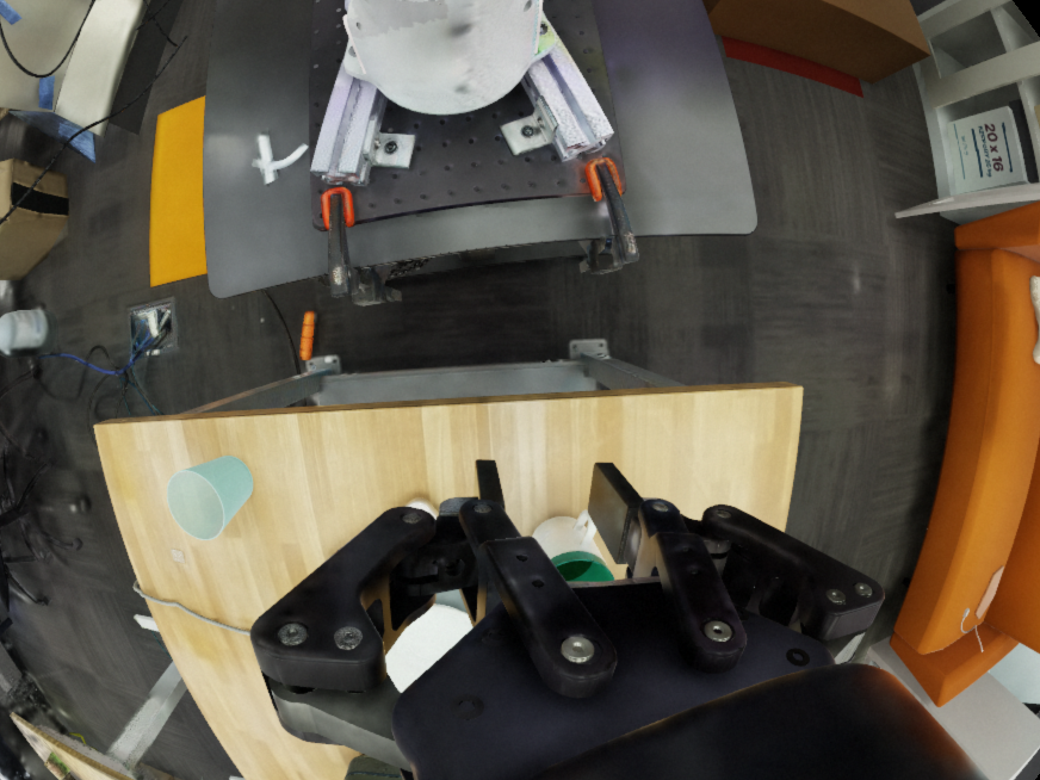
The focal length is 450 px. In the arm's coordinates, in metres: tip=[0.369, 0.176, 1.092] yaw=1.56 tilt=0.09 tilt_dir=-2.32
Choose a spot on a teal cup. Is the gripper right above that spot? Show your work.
Teal cup: at (205, 497)
Where the gripper would land: (498, 339)
Error right in the image ≈ -0.335 m
Error up in the image ≈ -0.147 m
Image right, in the arm's axes = (cos(yaw), sin(yaw)) = (cos(1.56), sin(1.56)) = (0.011, 1.000)
Image up, in the arm's axes = (-sin(yaw), cos(yaw)) = (-1.000, 0.011)
Move = error right * image right + error up * image up = -0.335 * (0.011, 1.000) + (-0.147) * (-1.000, 0.011) = (0.143, -0.337) m
New position = tip + move = (0.369, 0.176) + (0.143, -0.337) = (0.512, -0.161) m
Distance to move = sqrt(0.143^2 + (-0.337)^2) = 0.366 m
Lined up (within 0.02 m)? 0.366 >= 0.02, so no
